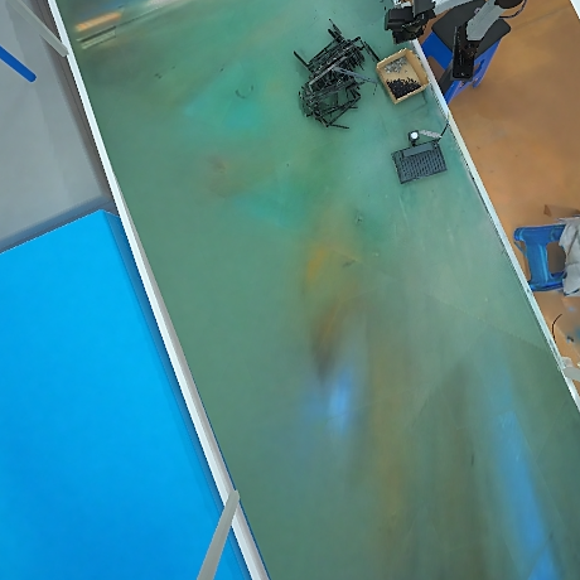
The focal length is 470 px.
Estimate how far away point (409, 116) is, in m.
1.815
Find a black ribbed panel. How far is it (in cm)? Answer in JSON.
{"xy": [416, 169], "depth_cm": 178.1}
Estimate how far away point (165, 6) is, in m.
1.943
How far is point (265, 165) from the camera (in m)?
1.869
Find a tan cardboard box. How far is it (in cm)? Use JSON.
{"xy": [412, 63], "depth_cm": 180.5}
